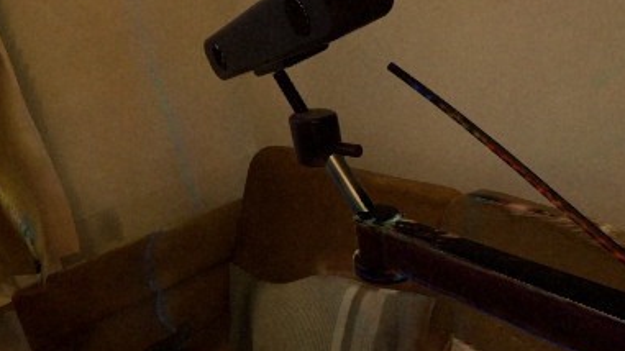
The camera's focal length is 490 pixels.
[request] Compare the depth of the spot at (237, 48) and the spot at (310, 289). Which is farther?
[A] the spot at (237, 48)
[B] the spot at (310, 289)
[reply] [B]
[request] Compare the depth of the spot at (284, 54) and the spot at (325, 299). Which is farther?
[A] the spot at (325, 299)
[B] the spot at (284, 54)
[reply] [A]
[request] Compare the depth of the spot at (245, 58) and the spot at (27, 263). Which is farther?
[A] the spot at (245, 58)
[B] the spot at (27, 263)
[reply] [B]
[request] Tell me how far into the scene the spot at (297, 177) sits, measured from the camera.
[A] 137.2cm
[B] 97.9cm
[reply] [A]
